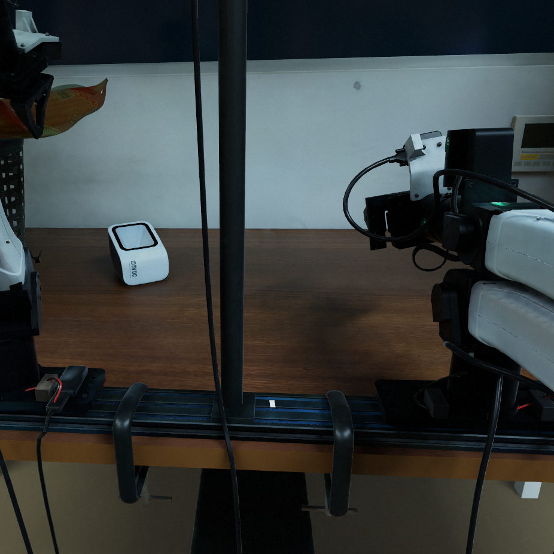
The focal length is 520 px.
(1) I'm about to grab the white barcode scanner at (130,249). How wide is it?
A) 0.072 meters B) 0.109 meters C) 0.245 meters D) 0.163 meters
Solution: B) 0.109 meters
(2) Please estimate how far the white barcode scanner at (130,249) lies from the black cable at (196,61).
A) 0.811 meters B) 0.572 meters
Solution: B) 0.572 meters
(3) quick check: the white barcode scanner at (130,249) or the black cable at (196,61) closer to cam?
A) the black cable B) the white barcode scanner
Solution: A) the black cable
